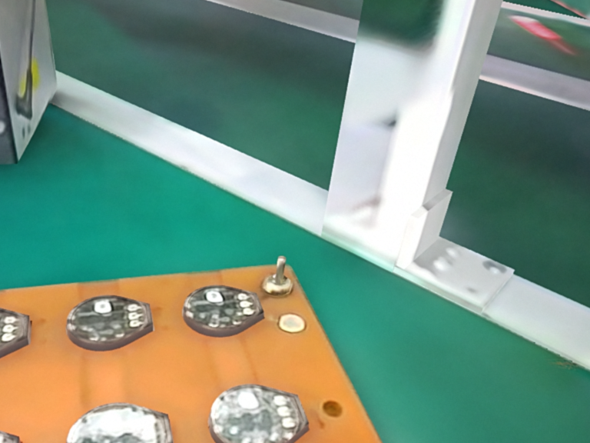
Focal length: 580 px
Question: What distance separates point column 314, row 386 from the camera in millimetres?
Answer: 187 millimeters

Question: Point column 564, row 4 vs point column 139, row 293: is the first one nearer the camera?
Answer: Nope

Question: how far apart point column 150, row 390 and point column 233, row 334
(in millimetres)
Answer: 37 millimeters

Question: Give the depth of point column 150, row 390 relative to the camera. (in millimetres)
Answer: 176 millimeters

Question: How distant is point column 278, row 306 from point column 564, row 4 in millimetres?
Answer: 911 millimeters

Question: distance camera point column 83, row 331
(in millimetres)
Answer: 190 millimeters

